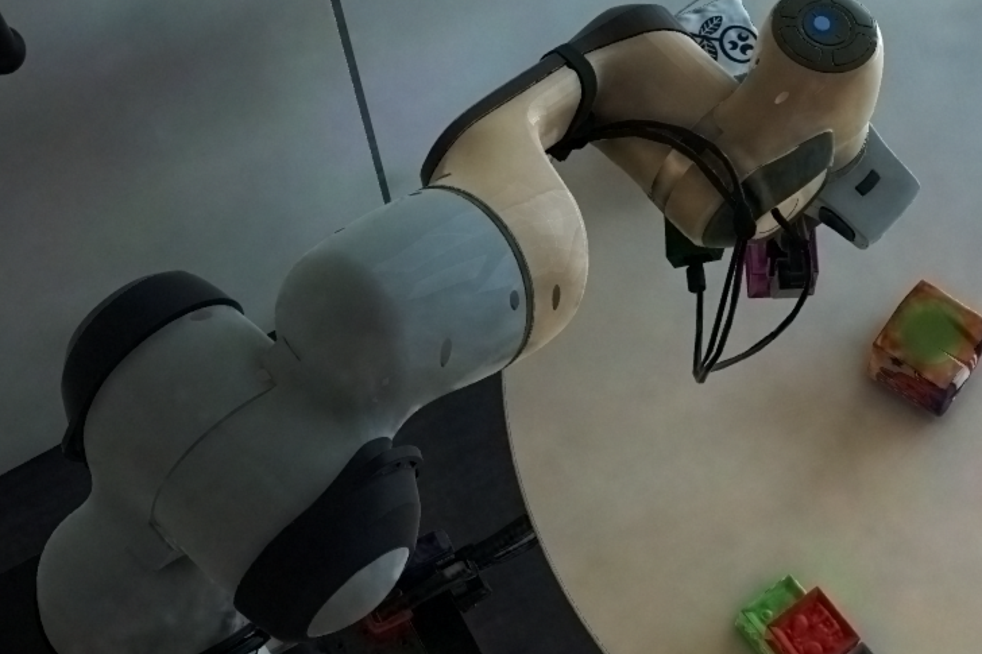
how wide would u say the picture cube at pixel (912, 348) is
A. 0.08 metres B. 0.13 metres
A. 0.08 metres
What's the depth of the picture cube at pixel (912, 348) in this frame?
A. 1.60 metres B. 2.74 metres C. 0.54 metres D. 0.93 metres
A. 1.60 metres
